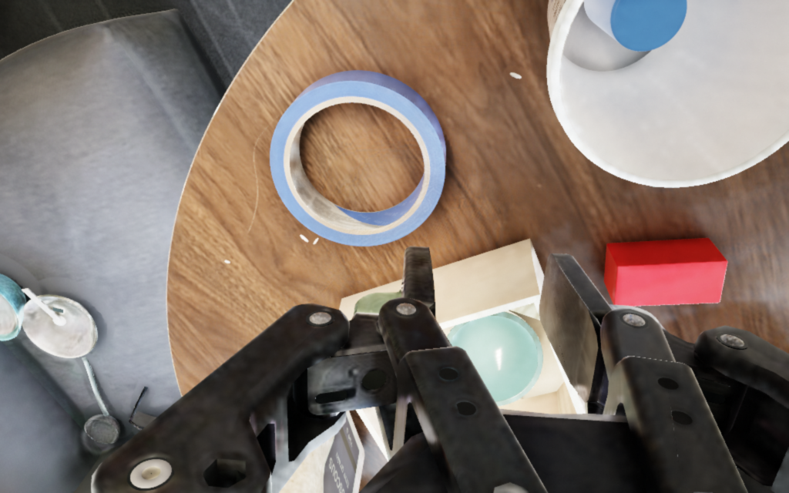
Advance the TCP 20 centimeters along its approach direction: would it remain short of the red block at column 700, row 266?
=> no
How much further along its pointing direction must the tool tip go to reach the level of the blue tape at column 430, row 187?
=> 15.1 centimeters
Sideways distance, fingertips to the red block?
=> right by 14.5 centimeters
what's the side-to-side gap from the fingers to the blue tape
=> left by 0.8 centimeters
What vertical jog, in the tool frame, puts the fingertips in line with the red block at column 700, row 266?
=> down by 5.9 centimeters
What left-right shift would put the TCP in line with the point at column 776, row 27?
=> right by 10.8 centimeters
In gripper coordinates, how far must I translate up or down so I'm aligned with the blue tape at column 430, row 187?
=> down by 1.7 centimeters
